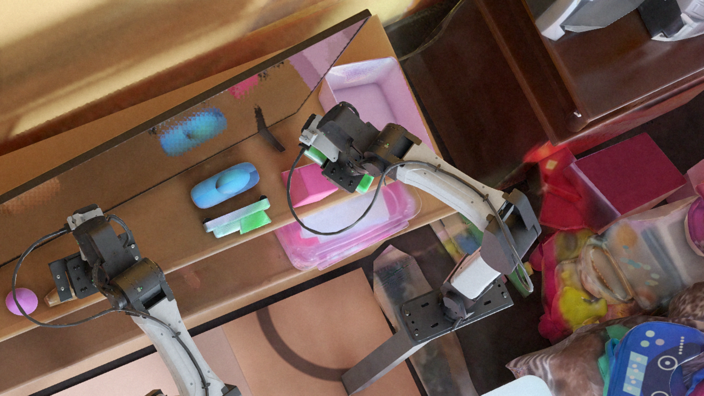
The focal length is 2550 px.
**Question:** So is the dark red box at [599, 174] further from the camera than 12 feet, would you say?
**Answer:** yes

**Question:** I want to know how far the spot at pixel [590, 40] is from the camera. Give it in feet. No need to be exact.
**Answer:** 16

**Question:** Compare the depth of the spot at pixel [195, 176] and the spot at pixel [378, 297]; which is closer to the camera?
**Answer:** spot at pixel [195, 176]

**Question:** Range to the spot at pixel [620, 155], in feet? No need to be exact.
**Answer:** 17

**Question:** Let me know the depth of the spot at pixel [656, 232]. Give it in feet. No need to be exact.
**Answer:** 17

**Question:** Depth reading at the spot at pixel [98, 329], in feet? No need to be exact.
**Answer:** 15

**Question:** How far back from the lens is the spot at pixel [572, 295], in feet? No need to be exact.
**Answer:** 17

